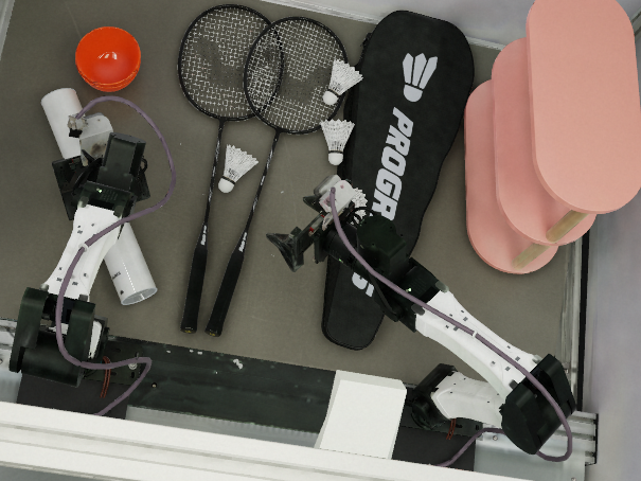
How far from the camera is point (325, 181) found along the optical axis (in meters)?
1.433

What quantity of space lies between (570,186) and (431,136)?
1.413 feet

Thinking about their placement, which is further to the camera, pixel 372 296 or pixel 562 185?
pixel 372 296

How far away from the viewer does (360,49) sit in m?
1.952

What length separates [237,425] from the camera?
167.5 cm

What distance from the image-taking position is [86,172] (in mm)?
1452

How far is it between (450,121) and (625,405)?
627mm

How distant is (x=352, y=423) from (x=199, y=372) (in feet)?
3.346

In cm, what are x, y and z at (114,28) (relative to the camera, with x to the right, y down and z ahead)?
(-37.5, -38.8, 178.2)

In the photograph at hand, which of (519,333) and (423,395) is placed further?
(519,333)

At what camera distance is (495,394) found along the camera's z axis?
1459 mm

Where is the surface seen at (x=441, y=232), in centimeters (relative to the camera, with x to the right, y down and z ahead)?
(23.0, -1.5, 185.7)

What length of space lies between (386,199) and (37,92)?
675 millimetres

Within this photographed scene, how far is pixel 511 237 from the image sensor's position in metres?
1.854

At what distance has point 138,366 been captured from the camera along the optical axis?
5.470 feet

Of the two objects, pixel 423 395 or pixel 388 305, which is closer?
pixel 388 305

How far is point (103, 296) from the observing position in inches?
67.26
